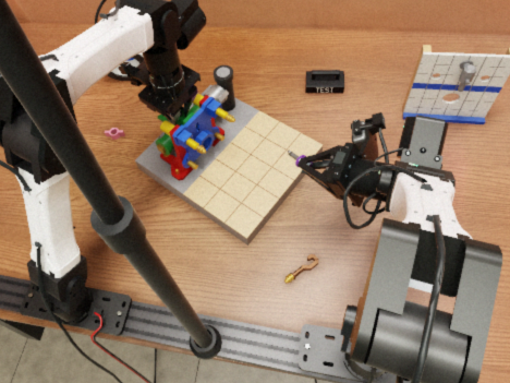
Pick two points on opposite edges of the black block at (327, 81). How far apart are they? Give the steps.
Real span ≈ 8.5 cm
Endpoints: (305, 81), (344, 81)
Apparent span = 344 − 305 = 39 px
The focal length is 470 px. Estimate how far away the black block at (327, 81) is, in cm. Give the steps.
Distance from the camera = focal length × real span ÷ apparent span = 470 × 8.5 ÷ 39 = 102.4 cm
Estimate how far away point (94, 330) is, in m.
0.810
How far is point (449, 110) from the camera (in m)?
0.959
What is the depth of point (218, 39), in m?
1.203
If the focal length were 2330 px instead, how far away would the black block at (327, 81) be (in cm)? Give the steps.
Distance from the camera = focal length × real span ÷ apparent span = 2330 × 8.5 ÷ 39 = 507.8 cm
